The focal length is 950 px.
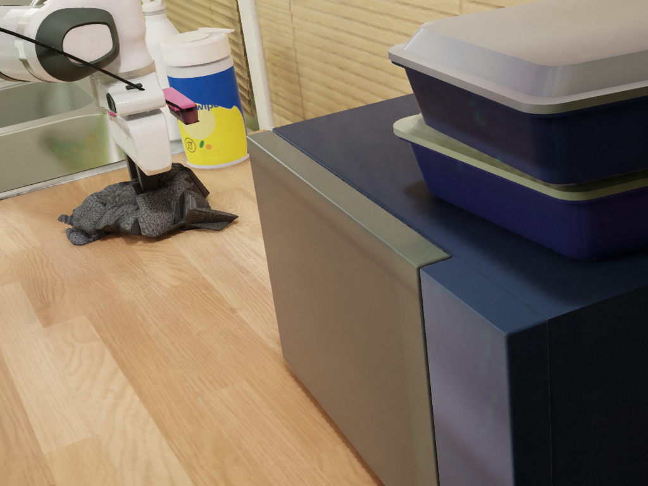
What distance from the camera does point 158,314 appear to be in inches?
43.02

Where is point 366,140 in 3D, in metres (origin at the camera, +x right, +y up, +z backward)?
(0.035, 0.086, -0.798)

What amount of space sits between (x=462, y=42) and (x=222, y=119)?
97.6 centimetres

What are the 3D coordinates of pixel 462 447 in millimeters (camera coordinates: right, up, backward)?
(85, -126, -587)

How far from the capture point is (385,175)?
718mm

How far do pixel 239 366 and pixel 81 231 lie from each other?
45.7 cm

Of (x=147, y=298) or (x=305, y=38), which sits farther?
(x=305, y=38)

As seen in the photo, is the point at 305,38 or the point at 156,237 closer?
the point at 156,237

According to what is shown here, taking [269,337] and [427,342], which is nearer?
[427,342]

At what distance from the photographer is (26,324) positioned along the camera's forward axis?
43.74 inches

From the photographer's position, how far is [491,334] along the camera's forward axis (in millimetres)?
508

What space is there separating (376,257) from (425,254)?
0.052 metres

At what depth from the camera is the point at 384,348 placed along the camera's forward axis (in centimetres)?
66.8

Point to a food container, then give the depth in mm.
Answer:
(592, 143), 490 mm

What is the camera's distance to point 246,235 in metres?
1.265

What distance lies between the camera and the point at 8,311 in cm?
115.0

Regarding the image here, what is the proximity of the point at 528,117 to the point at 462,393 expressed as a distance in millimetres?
173

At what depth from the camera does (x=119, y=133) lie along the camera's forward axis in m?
1.321

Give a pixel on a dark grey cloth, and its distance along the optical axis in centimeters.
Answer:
(99, 216), 130.2 centimeters
